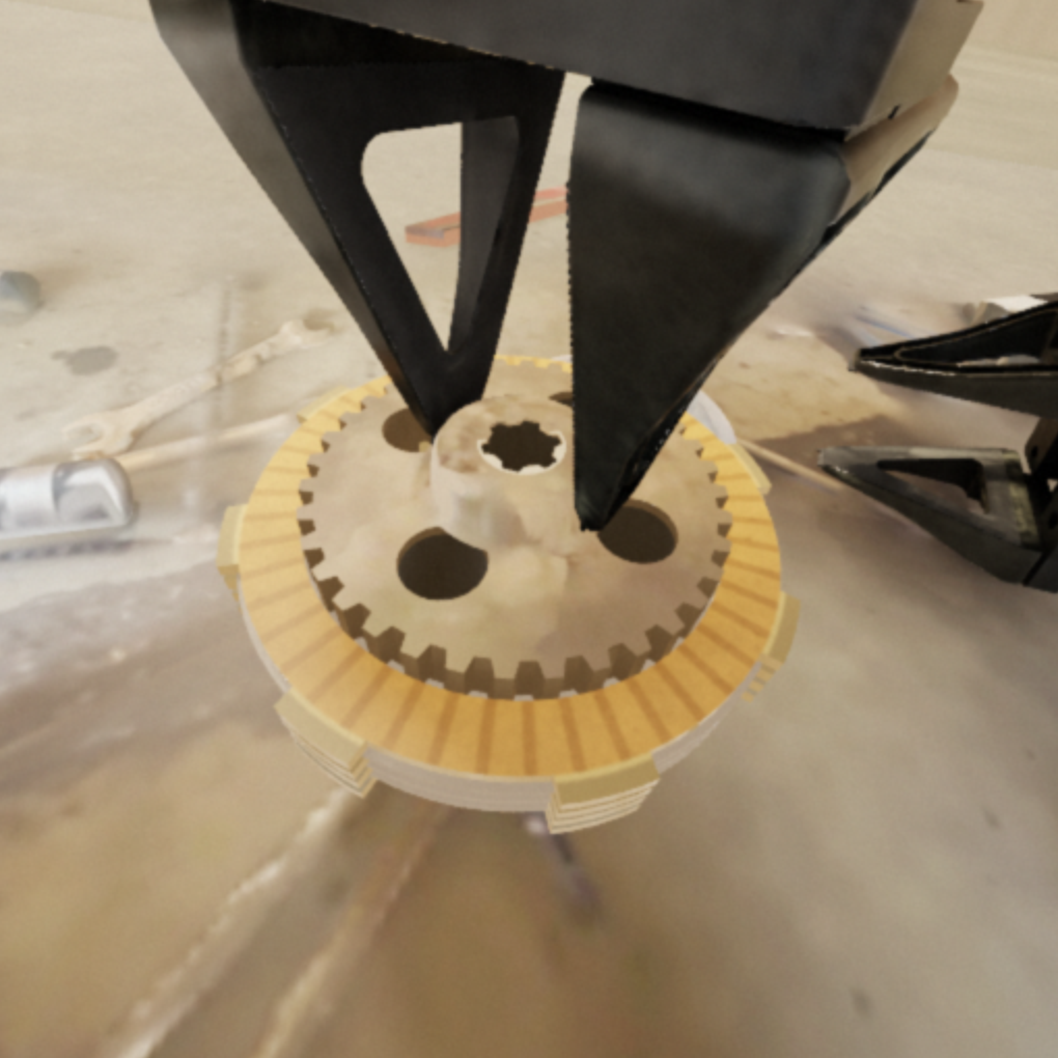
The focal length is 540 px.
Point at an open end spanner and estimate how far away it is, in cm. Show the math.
Location: (121, 424)
Opposite edges: (97, 434), (333, 324)
Apparent size = √((333 - 97)² + (434 - 324)²) = 260 px
True size ≈ 12.6 cm
Depth = focal length × true size / apparent size = 540 × 12.6 / 260 = 26.2 cm
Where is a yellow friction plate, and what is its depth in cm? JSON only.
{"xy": [386, 710], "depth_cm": 8.6}
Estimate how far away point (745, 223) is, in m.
0.036
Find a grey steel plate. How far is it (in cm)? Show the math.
Location: (370, 752)
Opposite edges: (369, 760), (545, 794)
Apparent size = √((545 - 369)² + (794 - 760)²) = 179 px
True size ≈ 2.8 cm
Depth = focal length × true size / apparent size = 540 × 2.8 / 179 = 8.4 cm
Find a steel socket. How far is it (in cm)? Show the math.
Location: (25, 496)
Opposite edges: (39, 464), (45, 533)
Apparent size = √((45 - 39)² + (533 - 464)²) = 69 px
True size ≈ 2.4 cm
Depth = focal length × true size / apparent size = 540 × 2.4 / 69 = 18.8 cm
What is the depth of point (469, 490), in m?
0.099
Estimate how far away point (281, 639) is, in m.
0.093
